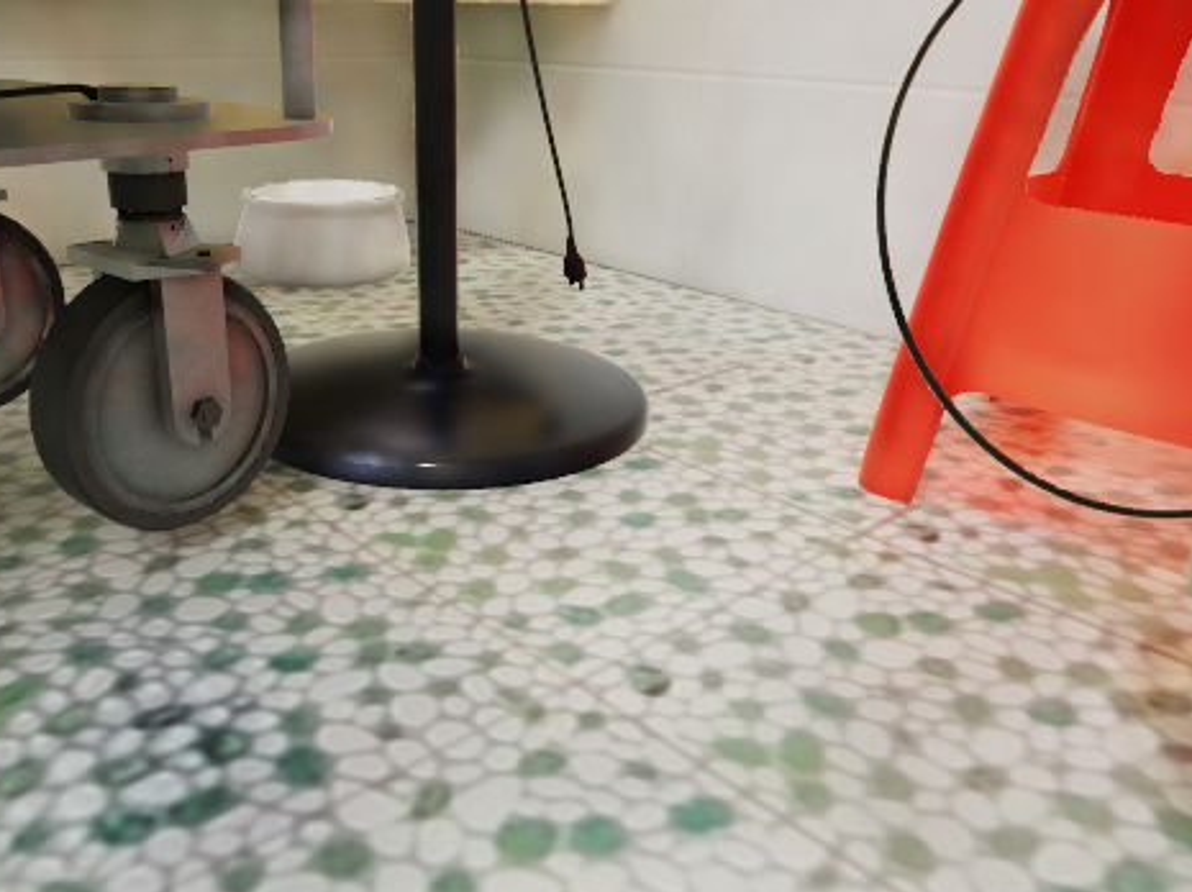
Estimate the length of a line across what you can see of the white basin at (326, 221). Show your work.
Actual size ≈ 24.0 cm
Opposite edges: (235, 234), (407, 234)
Size in the image = 407 − 235 = 172 px
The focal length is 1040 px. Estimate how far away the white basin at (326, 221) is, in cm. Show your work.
Distance = focal length × actual size / size in the image = 1040 × 24.0 / 172 = 145.1 cm
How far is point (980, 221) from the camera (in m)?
0.74
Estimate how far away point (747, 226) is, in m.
1.35
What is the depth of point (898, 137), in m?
1.17
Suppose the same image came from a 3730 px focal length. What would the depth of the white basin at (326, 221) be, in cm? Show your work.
Distance = focal length × actual size / size in the image = 3730 × 24.0 / 172 = 520.5 cm
